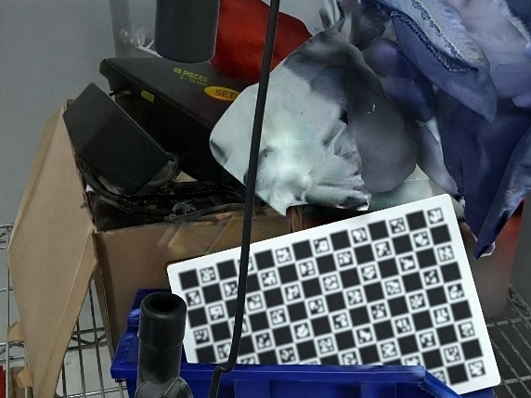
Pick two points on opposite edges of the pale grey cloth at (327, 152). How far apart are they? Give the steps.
Real size ≈ 17.8 cm
Opposite edges: (279, 64), (359, 210)
Apparent size = √((359 − 279)² + (210 − 64)²) = 166 px
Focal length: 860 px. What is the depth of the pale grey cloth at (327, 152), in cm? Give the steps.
Depth = focal length × real size / apparent size = 860 × 17.8 / 166 = 92.2 cm
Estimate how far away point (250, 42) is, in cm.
101.6
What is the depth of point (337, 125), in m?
0.861
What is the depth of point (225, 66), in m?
1.032
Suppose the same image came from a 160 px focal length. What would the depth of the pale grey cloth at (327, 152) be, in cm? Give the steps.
Depth = focal length × real size / apparent size = 160 × 17.8 / 166 = 17.2 cm
